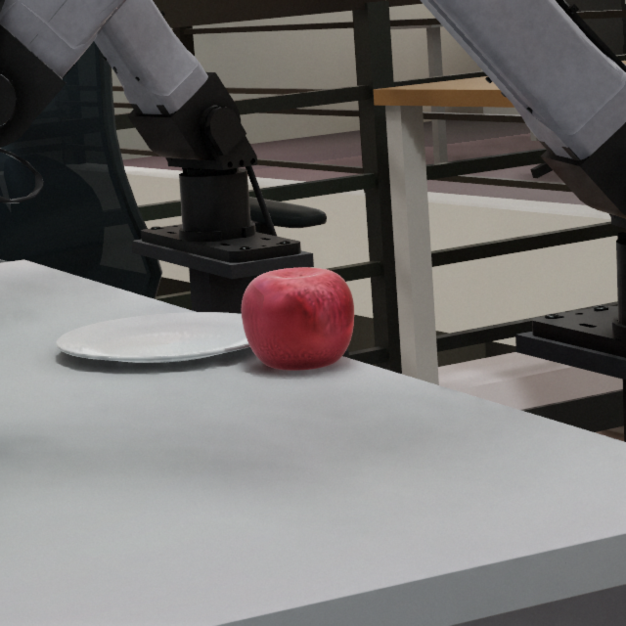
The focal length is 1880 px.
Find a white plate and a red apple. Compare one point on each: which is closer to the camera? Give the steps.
White plate: pixel (184, 340), depth: about 131.8 cm
Red apple: pixel (316, 326), depth: about 119.1 cm
Compare the depths: 119.1 < 131.8
Closer to the camera: red apple
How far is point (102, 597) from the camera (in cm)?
79.7
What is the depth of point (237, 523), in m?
0.888
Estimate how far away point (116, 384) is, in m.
1.209
